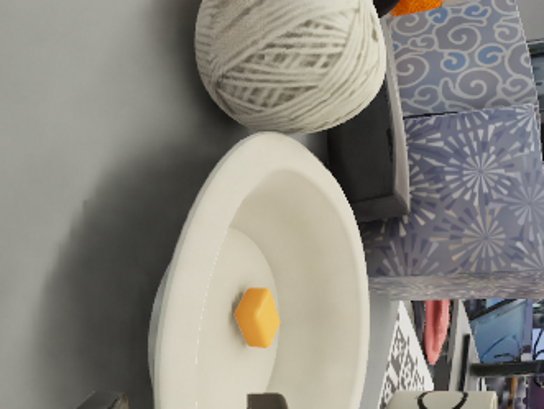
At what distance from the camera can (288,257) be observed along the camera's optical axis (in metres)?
0.230

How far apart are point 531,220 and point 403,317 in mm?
211

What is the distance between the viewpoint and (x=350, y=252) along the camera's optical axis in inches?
9.04

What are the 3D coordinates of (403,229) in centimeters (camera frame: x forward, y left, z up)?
(30.5, -8.3, -1.6)

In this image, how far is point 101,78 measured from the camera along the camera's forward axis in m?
0.149

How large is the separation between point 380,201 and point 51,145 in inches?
7.15

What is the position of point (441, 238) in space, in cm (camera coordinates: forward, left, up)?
(29.0, -10.4, -2.1)

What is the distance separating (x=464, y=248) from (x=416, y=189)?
0.051 m

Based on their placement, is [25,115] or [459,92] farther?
[459,92]

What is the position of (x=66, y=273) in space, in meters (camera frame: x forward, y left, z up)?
(0.133, 0.059, -0.020)

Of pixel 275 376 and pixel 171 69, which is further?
pixel 275 376

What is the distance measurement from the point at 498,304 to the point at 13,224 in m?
0.913

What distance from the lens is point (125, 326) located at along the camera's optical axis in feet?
0.497

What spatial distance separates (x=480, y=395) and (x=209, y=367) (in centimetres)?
29.4

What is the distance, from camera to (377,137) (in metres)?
0.270

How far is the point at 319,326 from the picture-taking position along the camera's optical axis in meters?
0.236

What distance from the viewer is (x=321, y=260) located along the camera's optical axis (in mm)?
231

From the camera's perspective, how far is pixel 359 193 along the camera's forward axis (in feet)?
0.899

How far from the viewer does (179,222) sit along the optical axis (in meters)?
0.179

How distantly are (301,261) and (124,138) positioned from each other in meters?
0.109

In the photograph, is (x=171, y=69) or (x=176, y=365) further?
(x=171, y=69)

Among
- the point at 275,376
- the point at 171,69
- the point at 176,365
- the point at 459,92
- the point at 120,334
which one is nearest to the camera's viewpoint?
the point at 176,365

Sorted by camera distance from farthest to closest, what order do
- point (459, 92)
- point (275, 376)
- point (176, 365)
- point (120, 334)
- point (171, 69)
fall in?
point (459, 92) > point (275, 376) > point (171, 69) > point (120, 334) > point (176, 365)
